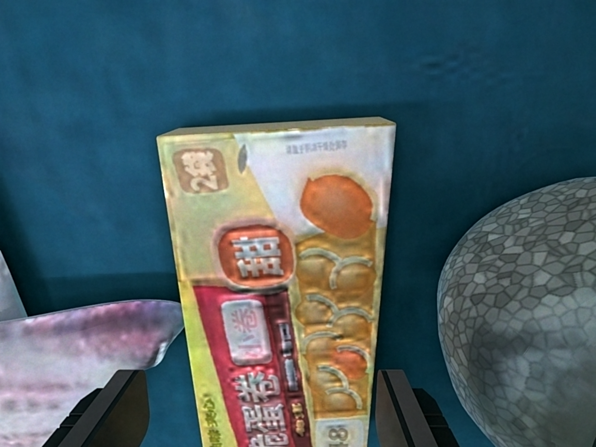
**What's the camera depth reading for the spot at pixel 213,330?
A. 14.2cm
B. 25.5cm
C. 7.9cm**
A

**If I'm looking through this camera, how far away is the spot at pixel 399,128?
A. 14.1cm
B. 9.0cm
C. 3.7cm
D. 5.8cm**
A

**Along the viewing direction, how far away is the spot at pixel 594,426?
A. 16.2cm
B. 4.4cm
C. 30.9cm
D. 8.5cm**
D

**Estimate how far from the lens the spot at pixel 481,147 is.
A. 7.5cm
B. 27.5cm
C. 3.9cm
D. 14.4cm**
D

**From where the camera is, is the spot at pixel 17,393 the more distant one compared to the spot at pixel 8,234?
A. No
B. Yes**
A

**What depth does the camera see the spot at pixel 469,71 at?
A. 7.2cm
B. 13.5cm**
B

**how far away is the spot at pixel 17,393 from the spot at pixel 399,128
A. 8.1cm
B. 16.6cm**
B

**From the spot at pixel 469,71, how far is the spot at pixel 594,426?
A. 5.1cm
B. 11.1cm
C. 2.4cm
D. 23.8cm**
B

